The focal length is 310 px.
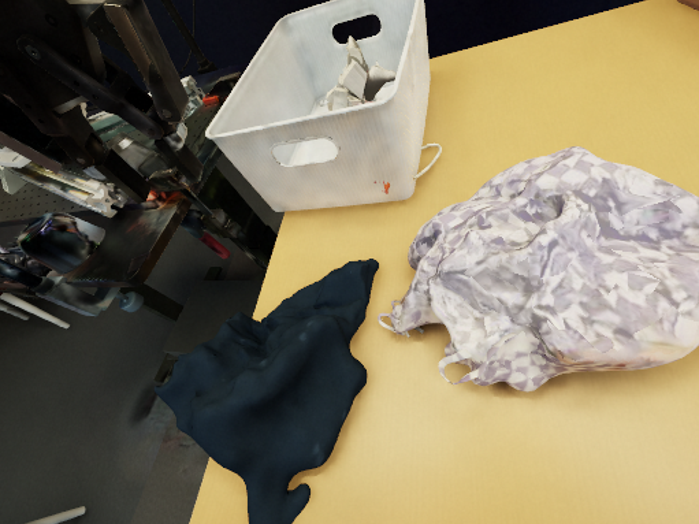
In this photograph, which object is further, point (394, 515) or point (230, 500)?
point (230, 500)

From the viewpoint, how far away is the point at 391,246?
462 millimetres

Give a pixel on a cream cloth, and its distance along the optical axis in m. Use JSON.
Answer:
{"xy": [359, 86], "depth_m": 0.564}

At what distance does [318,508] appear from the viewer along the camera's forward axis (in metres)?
0.289

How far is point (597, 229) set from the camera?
0.821 feet

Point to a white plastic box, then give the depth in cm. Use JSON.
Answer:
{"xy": [302, 52], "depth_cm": 74.3}

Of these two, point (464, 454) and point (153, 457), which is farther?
point (153, 457)

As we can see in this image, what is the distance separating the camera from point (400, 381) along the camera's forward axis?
0.336m

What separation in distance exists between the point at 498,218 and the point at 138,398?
1.716 m

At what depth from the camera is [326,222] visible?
1.798 feet

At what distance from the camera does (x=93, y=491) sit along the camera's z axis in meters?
1.239

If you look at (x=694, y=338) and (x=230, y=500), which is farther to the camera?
(x=230, y=500)

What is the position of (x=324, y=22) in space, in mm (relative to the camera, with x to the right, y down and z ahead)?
(-31, -457, 691)

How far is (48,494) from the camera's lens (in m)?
1.311

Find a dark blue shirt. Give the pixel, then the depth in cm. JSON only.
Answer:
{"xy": [283, 394], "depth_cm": 31.1}

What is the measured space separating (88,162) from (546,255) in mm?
357

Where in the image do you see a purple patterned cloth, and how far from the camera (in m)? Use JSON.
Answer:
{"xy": [598, 281], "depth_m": 0.229}

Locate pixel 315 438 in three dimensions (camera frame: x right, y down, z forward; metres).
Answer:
(-0.031, 0.187, 0.302)

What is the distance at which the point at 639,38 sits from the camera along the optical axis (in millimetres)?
539

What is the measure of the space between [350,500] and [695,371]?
354 mm

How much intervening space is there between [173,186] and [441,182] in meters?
0.416
